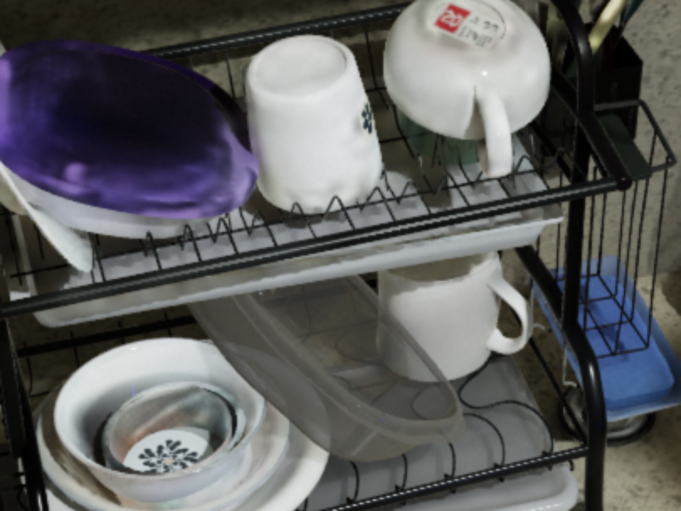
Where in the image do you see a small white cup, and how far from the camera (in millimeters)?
(328, 111), 1209 millimeters

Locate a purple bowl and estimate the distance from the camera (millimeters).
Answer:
(150, 121), 1237 millimeters

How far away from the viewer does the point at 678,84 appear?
1.53 meters

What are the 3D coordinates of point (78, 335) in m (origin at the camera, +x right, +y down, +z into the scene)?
(-0.211, 0.064, 1.531)

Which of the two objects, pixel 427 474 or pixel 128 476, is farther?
pixel 427 474

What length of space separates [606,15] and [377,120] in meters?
0.18

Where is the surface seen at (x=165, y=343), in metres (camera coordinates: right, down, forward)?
(-0.128, 0.065, 1.394)

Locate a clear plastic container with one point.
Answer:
(279,347)

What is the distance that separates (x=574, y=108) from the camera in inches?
49.95

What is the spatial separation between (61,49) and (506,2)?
304 mm

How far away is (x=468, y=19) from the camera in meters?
1.24

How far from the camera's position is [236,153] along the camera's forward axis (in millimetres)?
1249

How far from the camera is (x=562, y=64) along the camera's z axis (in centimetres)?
143.1

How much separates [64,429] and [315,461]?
0.18 meters

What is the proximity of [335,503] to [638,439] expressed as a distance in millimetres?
255

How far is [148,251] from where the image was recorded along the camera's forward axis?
1277 millimetres

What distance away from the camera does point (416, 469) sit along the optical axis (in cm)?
142.6

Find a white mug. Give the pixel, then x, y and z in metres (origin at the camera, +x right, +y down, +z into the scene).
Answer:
(438,42), at (0.063, -0.138, 1.223)

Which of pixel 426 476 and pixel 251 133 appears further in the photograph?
pixel 426 476

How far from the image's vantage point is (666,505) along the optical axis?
143.9 centimetres
